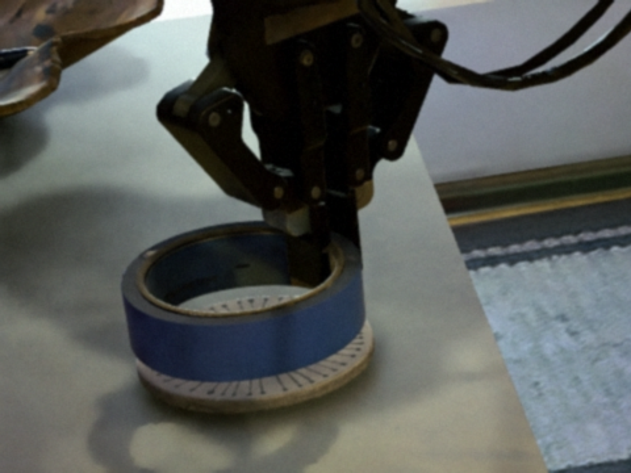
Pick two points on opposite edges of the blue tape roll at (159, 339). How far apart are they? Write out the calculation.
Real span ≈ 9.2 cm
Edges: (126, 315), (362, 286)
Span in the image = sqrt((362 - 126)^2 + (315 - 286)^2) = 238 px
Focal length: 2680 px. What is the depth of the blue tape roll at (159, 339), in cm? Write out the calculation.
Depth = focal length * real span / span in the image = 2680 * 9.2 / 238 = 103.6 cm
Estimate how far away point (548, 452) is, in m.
2.640
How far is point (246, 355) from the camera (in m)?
1.013
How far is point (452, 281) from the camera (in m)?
1.231
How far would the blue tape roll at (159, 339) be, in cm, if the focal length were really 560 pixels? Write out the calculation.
Depth = focal length * real span / span in the image = 560 * 9.2 / 238 = 21.6 cm
